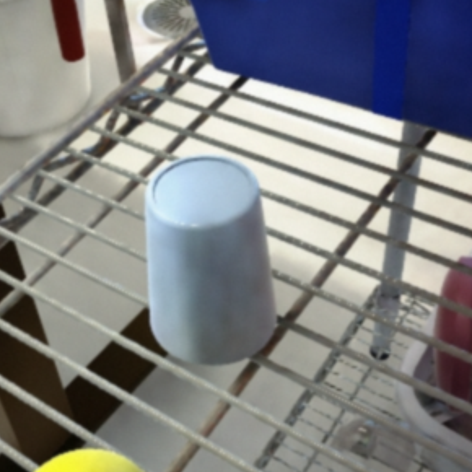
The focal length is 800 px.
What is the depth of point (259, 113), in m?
1.577
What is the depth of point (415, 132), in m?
0.856
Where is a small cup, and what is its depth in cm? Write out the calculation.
Pixel: (220, 323)
Edges: (204, 154), (216, 366)
Size in the image = sqrt((216 - 204)^2 + (366 - 154)^2) = 212 px
Actual size ≈ 7.7 cm
Depth = focal length * actual size / size in the image = 800 * 7.7 / 212 = 29.1 cm
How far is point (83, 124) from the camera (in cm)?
40.8
